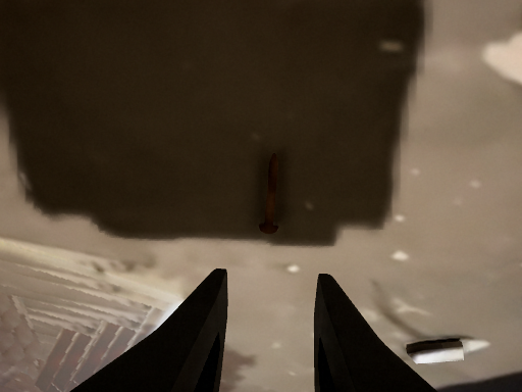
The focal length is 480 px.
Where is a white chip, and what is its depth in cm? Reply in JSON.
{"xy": [424, 351], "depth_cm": 16.6}
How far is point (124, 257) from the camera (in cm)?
15.4
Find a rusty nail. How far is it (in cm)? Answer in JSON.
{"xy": [266, 224], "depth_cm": 14.0}
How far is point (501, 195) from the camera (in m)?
0.136
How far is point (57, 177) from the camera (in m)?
0.139
